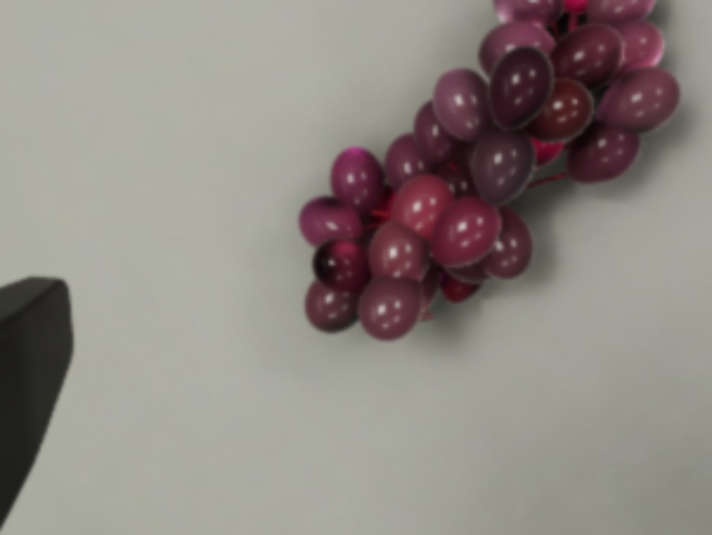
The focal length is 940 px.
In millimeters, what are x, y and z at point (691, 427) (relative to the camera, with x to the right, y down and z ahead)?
(101, 48, 280)

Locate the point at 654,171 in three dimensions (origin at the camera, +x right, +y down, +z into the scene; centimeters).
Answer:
(9.0, -2.9, 28.2)

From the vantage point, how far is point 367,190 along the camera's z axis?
0.282 metres

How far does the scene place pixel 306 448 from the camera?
0.317 m

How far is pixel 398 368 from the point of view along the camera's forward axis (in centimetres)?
30.7

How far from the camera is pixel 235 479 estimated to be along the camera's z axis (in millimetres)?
326

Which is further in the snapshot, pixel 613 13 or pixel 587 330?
pixel 587 330

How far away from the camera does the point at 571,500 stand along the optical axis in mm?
291

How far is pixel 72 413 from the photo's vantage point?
1.132 feet

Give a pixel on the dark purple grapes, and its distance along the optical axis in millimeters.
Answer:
(382,266), 265 millimeters

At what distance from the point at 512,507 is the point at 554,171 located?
0.107 m

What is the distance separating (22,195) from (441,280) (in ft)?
0.539

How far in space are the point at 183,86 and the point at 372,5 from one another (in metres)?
0.072

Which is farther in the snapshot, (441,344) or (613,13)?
(441,344)

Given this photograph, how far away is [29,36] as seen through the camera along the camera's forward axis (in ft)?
1.142

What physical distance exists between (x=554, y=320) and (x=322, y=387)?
80 millimetres

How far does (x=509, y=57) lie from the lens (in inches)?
9.57
